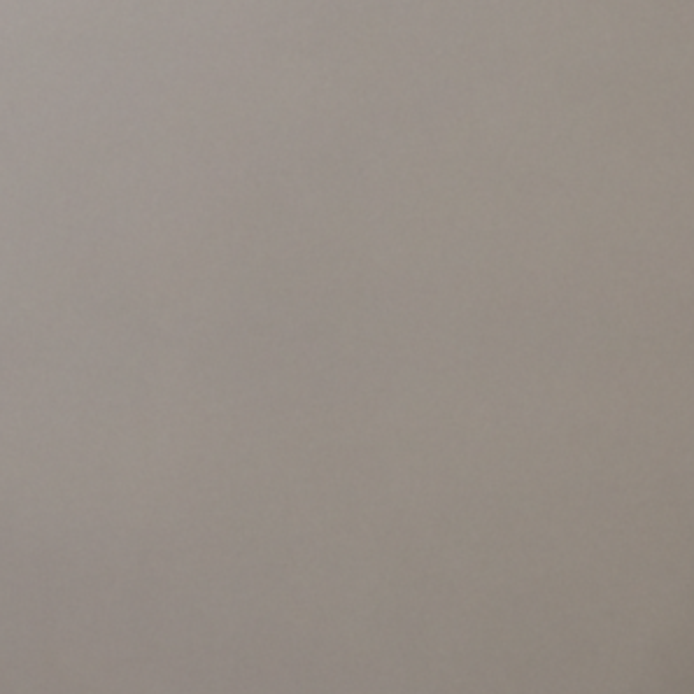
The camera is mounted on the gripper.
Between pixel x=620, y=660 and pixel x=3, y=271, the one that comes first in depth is pixel x=620, y=660.
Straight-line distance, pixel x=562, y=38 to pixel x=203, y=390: 102 mm.
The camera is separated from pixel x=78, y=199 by 323 mm.
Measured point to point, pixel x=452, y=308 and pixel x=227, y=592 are 71 mm apart.
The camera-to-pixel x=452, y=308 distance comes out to 304 mm.
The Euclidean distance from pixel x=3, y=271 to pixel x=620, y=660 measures 147 mm.
